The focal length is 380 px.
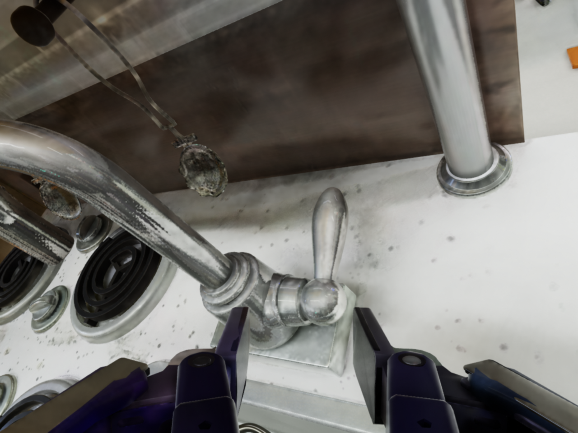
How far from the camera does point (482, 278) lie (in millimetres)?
209

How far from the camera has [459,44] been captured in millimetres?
171

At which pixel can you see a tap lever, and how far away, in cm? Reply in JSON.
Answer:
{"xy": [318, 298], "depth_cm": 19.0}

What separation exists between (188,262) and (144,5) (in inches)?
5.47

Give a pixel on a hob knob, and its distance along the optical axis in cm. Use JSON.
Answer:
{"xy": [47, 306], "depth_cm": 39.4}

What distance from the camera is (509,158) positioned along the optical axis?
0.776 feet

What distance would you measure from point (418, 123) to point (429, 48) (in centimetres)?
8.3

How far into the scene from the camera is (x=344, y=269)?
0.837 ft

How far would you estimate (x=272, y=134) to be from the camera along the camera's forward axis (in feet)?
0.98

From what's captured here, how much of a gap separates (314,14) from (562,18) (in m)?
1.20

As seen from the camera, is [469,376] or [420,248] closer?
[469,376]

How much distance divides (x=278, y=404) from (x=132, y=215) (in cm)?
14.3

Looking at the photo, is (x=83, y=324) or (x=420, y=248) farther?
(x=83, y=324)

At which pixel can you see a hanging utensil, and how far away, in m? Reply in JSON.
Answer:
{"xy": [207, 179], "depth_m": 0.273}

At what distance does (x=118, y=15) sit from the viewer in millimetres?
211

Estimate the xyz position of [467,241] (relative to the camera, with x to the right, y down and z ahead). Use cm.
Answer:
(10.6, 1.5, 22.4)

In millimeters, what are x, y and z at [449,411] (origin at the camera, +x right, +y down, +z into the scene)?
(29, 36, 70)

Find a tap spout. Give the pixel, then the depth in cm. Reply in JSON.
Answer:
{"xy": [174, 238], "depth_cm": 16.8}

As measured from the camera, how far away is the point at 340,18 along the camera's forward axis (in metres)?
0.20

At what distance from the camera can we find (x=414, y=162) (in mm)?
277

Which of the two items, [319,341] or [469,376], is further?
[319,341]
